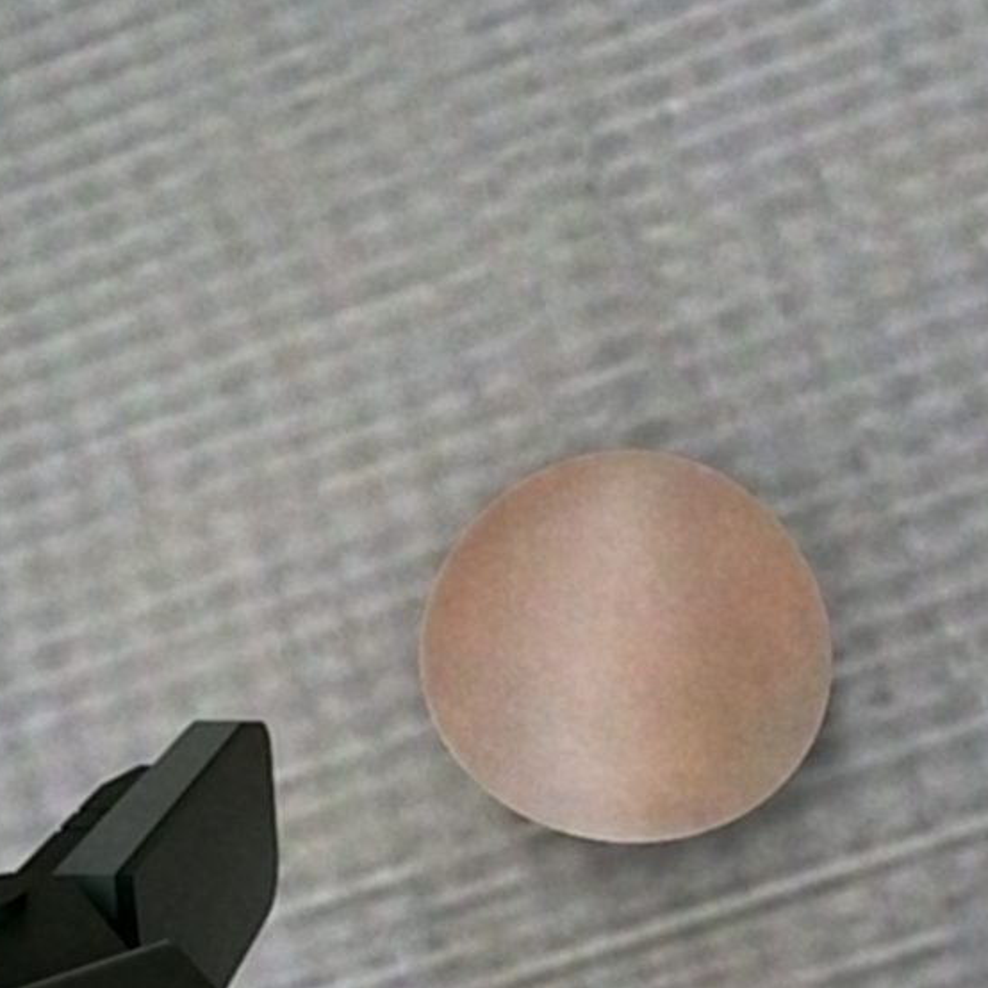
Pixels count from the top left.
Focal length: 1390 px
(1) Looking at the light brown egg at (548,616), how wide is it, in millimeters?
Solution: approx. 60 millimeters
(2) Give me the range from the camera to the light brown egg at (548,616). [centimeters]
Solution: approx. 19.0 centimeters
